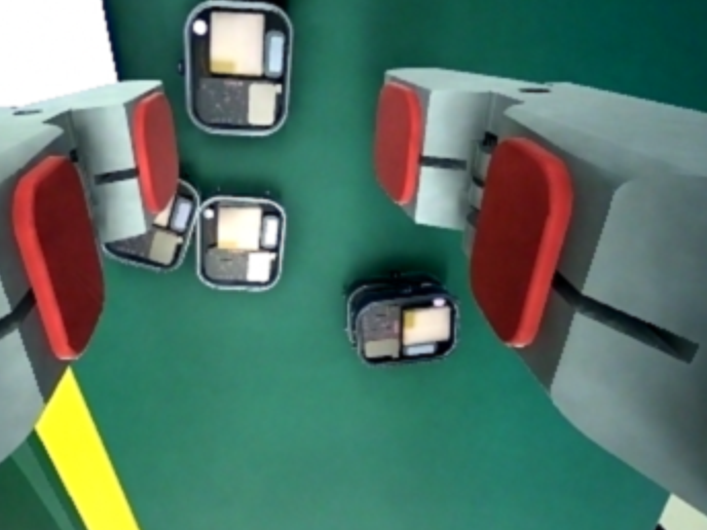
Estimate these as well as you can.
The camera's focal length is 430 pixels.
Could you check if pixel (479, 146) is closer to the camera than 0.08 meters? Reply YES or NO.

NO

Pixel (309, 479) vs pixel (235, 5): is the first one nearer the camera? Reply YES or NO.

NO

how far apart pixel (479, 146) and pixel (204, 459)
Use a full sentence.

Measured point to point, pixel (479, 146) and pixel (204, 459) are 0.242 meters apart.

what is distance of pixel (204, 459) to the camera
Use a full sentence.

The distance from the camera to pixel (204, 459) is 0.257 meters.

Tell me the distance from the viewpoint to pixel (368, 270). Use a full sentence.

Pixel (368, 270) appears at a camera distance of 0.208 meters.

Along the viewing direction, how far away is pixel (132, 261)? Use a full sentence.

The camera depth at pixel (132, 261) is 0.168 meters.

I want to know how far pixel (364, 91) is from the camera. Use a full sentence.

From the viewpoint of this photo, pixel (364, 91) is 0.164 meters away.

